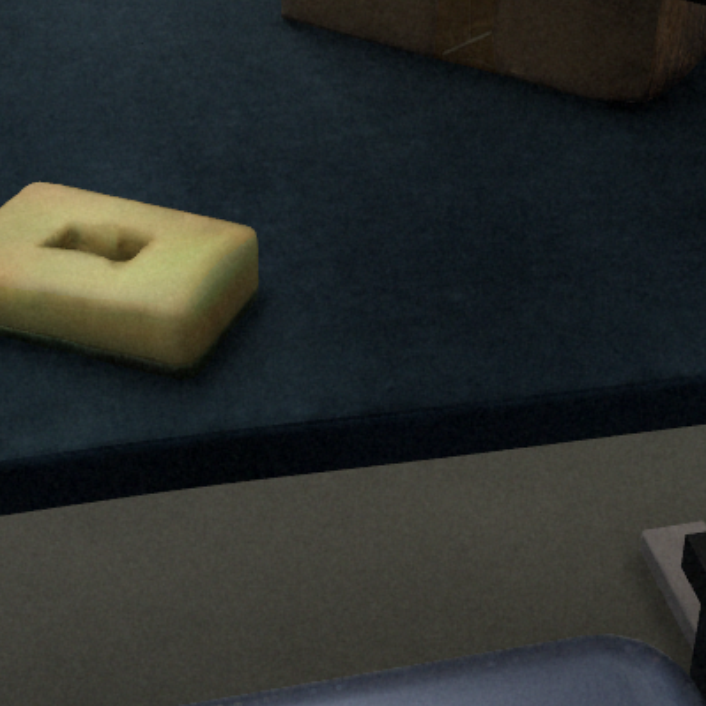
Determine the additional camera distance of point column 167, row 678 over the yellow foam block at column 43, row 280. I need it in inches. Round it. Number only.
34
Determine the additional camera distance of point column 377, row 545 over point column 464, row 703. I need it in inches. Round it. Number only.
47
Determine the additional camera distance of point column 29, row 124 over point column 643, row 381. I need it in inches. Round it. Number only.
7
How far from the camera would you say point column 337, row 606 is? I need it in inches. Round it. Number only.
63
